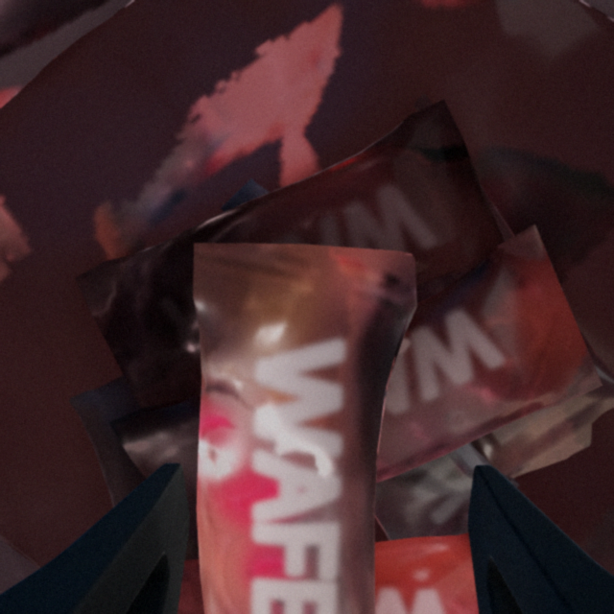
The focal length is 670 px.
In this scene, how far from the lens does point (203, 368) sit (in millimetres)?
119

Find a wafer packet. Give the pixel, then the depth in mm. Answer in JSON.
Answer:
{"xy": [307, 532], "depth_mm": 120}

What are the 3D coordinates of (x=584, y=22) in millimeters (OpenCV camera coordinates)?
(54, -55, 131)

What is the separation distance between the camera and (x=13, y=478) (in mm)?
150

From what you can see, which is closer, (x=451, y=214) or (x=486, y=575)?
(x=486, y=575)

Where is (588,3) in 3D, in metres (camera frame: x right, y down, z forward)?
(0.057, -0.061, 0.136)

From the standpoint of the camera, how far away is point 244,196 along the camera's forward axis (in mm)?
134

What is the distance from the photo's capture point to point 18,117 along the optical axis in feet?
0.440

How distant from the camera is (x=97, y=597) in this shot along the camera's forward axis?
0.077m

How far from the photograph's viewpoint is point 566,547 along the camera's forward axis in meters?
0.083

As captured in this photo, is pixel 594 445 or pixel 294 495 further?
pixel 594 445

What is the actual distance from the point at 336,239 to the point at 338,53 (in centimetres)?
3.8

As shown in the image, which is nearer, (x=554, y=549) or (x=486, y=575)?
(x=554, y=549)

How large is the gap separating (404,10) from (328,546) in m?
0.099

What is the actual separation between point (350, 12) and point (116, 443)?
0.319 feet

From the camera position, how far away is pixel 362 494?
0.121 metres

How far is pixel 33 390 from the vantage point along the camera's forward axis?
0.143 meters

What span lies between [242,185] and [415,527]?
0.081m
